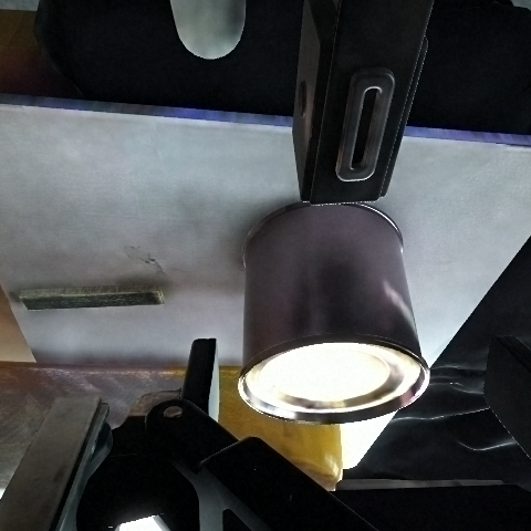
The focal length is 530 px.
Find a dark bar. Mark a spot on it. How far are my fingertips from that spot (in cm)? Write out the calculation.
Where the fingertips would meet: pixel (343, 348), depth: about 16.9 cm
Dark bar: pixel (132, 297), depth: about 21.3 cm
Ahead = object depth - fingertip depth = 21.3 - 16.9 = 4.4 cm
Right of the fingertips: about -7.8 cm
Down from the fingertips: about -1.4 cm
Distance = sqrt(ahead^2 + right^2 + down^2) = sqrt(4.4^2 + (-7.8)^2 + (-1.4)^2) = 9.1 cm
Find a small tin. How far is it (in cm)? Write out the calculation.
Pixel: (346, 290)
Edges: (243, 311), (413, 315)
Size in pixels = sqrt((413 - 243)^2 + (315 - 311)^2) = 170 px
True size: about 5.3 cm
Depth = focal length * true size / size in pixels = 530 * 5.3 / 170 = 16.5 cm
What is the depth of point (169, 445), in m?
0.101
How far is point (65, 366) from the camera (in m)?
0.253
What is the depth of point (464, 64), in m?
0.158
